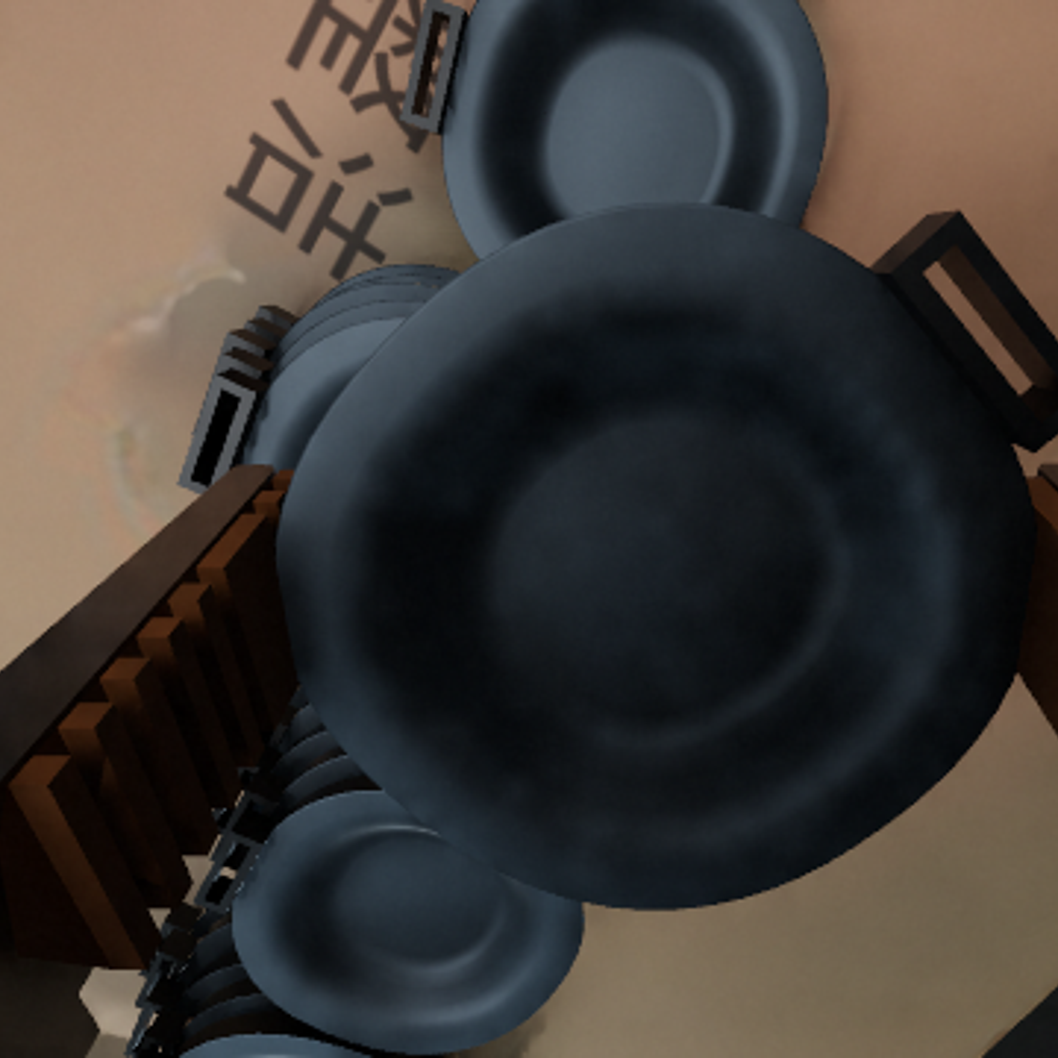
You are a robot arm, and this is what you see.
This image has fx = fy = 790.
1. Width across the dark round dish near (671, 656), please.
6.7 cm
